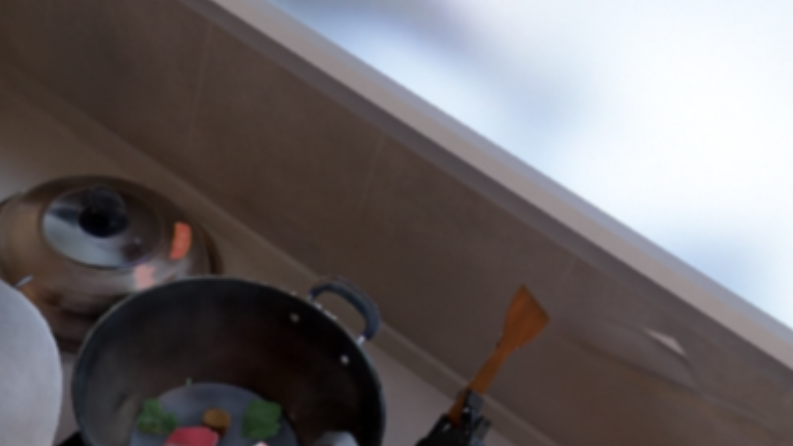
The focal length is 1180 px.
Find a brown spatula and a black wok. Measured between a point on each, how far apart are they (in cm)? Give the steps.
Brown spatula: at (531, 315), depth ≈ 129.7 cm
Black wok: at (307, 368), depth ≈ 146.3 cm
Difference in the image plane ≈ 27.4 cm
Depth difference = 146.3 - 129.7 = 16.6 cm
Straight-line distance = √(difference in the image plane² + depth difference²) = √(27.4² + 16.6²) = 32.0 cm
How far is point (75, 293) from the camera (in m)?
1.538
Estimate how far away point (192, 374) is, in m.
1.458
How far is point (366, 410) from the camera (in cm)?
139.2
